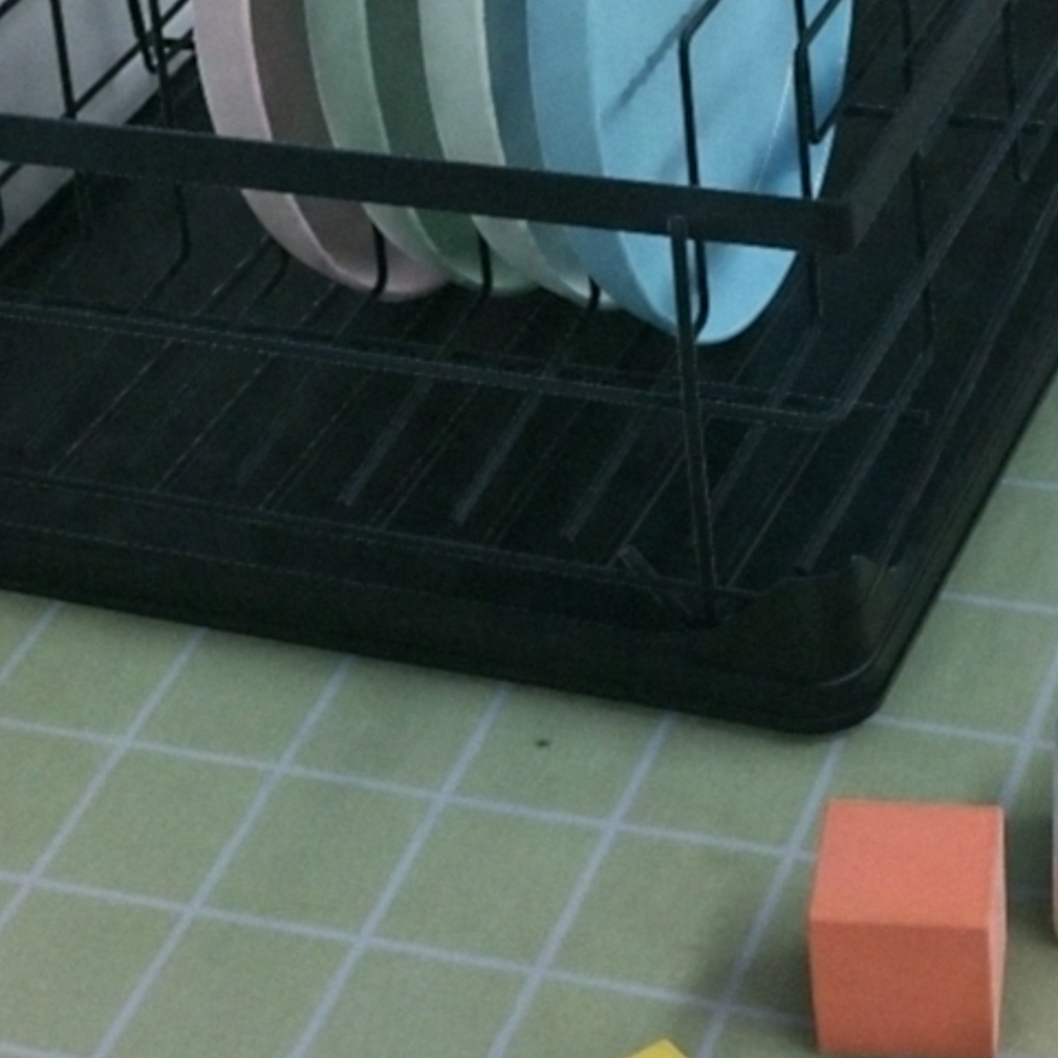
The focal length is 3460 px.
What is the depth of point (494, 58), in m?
0.831
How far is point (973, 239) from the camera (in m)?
0.905
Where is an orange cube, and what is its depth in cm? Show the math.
Pixel: (911, 988)
Opposite edges: (900, 1057), (911, 804)
Apparent span = √((911 − 900)² + (1057 − 804)²) = 253 px
Real span ≈ 4.9 cm
Depth = focal length × real span / apparent span = 3460 × 4.9 / 253 = 67.0 cm
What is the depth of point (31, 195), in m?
0.981
